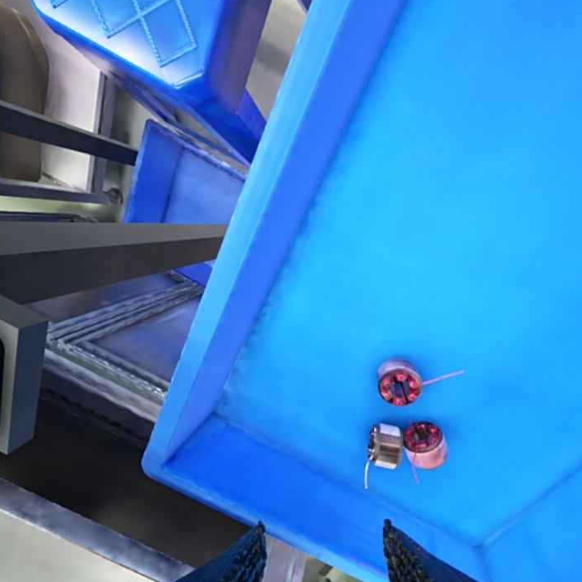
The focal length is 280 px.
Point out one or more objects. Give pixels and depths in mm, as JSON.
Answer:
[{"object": "copper wound stator", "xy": [386, 454], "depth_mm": 209}, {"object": "red wound stator", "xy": [400, 395], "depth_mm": 210}]

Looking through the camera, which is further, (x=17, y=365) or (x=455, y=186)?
(x=455, y=186)

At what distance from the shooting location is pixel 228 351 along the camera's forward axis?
22.6 centimetres

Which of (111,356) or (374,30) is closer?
(374,30)

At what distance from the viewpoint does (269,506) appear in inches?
8.65

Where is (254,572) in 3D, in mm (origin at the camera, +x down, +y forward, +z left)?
(107, 93, 13)

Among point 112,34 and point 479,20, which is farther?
point 112,34

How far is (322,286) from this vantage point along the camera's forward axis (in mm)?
230

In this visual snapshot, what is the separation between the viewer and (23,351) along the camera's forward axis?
0.441ft

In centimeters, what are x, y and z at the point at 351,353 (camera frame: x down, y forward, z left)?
(5.9, 23.6, -5.7)

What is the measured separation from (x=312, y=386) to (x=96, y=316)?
1.644ft

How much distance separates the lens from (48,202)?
1118 millimetres

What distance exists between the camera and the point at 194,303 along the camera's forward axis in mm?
786

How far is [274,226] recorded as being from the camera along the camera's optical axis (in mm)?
180

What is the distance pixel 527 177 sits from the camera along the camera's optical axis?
0.589 ft

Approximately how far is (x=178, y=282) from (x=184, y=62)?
53.3 cm

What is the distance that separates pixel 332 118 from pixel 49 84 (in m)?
1.028

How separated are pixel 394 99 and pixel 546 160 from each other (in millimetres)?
108
